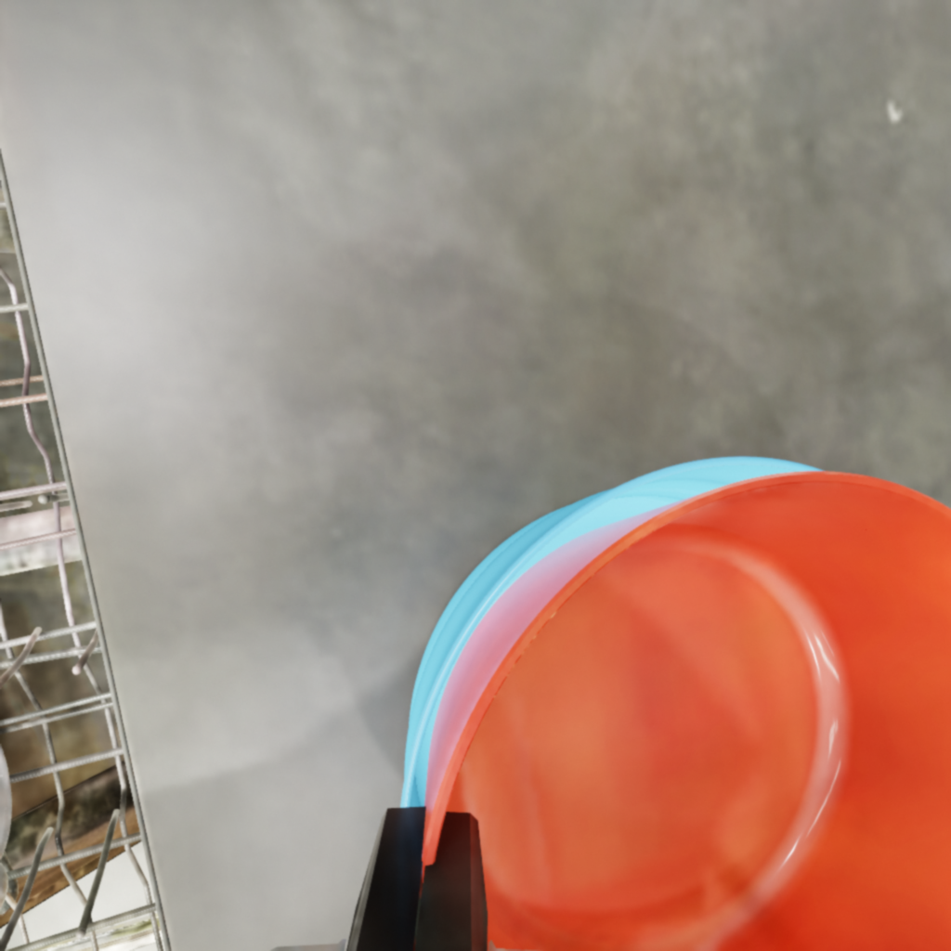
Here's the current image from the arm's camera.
Tell me if the dishwasher dish rack at (50, 527) is further right than the fingers.
=> No.
How much should the hand move up or down, in its own frame, to line up with the dishwasher dish rack at (50, 527)? (in metres) Leave out the unit. Use signs: + is down.
=> -0.019
What forward distance along the tool axis separates the fingertips from the dishwasher dish rack at (50, 527)? (in metres) Leave out the unit.
=> 0.281
